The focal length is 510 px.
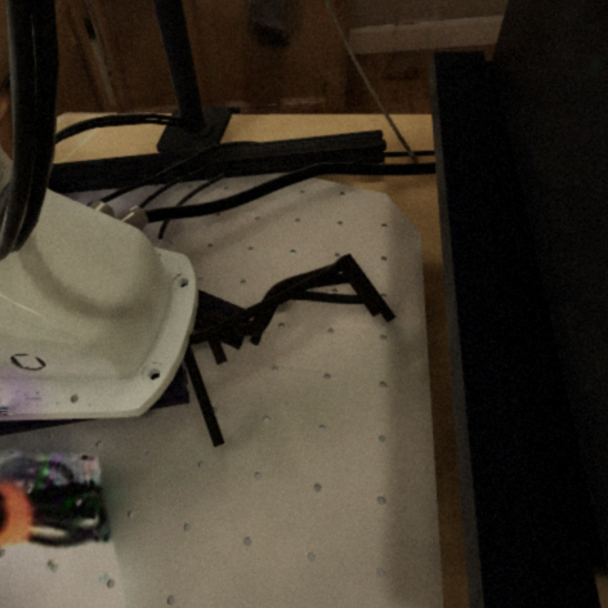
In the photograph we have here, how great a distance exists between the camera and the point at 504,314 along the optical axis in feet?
0.842

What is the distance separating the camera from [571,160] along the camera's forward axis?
0.239 m

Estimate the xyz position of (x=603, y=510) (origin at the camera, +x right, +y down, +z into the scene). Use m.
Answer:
(0.096, 0.066, 0.209)

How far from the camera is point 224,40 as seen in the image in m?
1.581

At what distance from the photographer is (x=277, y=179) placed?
47.8 cm

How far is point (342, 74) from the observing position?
1726 mm

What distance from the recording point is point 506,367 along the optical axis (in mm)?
242

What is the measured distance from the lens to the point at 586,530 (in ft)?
0.702

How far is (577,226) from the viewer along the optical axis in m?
0.232

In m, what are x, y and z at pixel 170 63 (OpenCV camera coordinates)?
(-0.147, -0.262, 0.490)

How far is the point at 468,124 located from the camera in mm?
332
